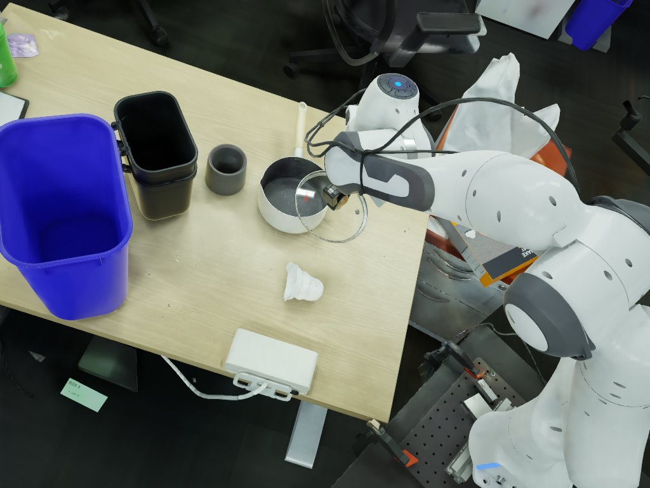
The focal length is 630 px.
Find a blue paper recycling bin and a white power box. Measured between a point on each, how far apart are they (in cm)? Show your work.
Blue paper recycling bin: at (44, 220), depth ≈ 130.4 cm
White power box: at (265, 354), depth ≈ 123.4 cm
Difference across the image ≈ 53.5 cm
Depth difference = 130.4 − 123.4 = 7.0 cm
Total distance = √(difference across the image² + depth difference²) = √(53.5² + 7.0²) = 54.0 cm
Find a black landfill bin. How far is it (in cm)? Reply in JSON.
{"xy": [159, 197], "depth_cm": 128.1}
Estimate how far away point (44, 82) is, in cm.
149.0
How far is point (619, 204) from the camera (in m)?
0.731
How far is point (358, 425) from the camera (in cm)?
202.3
